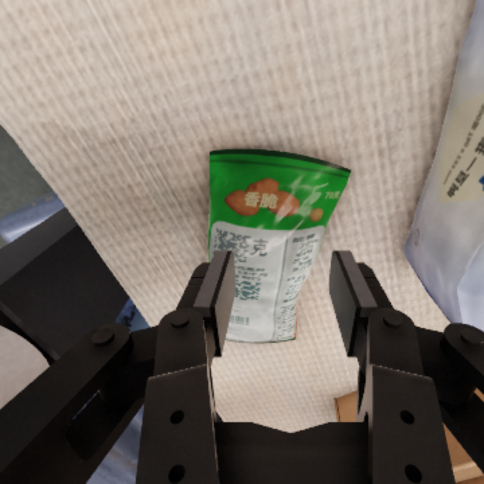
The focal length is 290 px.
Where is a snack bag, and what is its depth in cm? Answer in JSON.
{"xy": [287, 194], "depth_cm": 20.9}
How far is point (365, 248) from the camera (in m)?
0.261
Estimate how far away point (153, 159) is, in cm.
21.9
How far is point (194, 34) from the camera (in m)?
0.180
